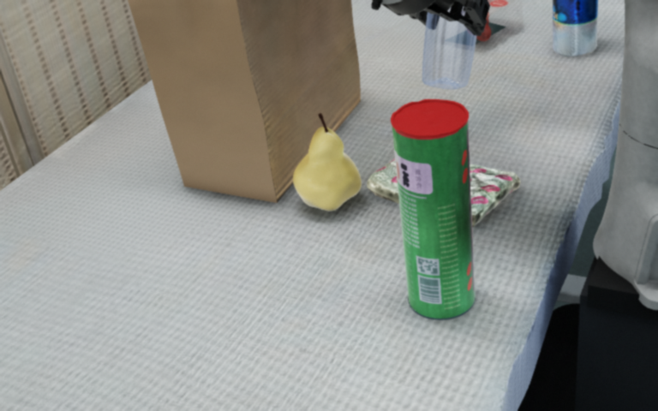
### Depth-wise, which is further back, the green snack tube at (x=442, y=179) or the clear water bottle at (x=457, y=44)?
The clear water bottle.

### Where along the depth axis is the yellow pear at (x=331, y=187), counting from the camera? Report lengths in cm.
95.9 cm.

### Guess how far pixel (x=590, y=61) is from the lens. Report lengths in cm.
124.2 cm.

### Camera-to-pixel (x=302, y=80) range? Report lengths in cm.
104.7 cm.

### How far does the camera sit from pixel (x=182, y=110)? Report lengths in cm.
101.1 cm.

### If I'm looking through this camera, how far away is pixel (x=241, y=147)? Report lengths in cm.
100.5 cm.

